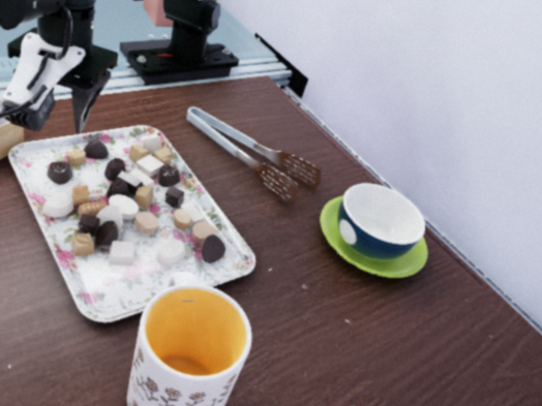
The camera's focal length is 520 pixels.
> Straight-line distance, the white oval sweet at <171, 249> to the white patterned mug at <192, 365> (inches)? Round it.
6 in
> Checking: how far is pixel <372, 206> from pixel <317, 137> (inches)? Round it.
8 in
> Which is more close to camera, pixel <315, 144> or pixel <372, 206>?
pixel <372, 206>
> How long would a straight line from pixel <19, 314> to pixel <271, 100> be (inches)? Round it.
23 in
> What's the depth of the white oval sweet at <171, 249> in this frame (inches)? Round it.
23 in
